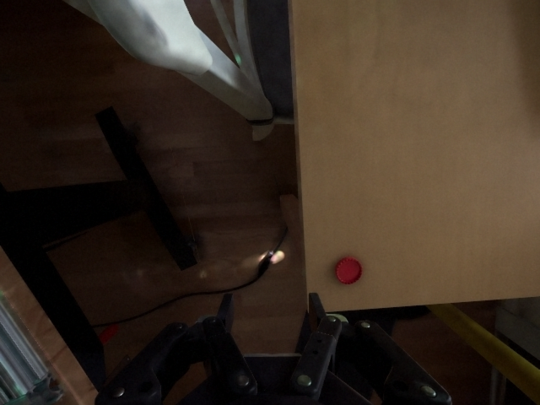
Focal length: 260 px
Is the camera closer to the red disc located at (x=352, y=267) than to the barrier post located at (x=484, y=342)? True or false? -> true
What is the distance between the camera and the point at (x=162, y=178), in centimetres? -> 103.3 cm
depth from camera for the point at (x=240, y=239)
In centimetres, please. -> 107.4 cm
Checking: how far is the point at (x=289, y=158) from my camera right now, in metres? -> 1.031 m
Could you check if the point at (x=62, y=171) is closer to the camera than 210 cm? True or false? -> true
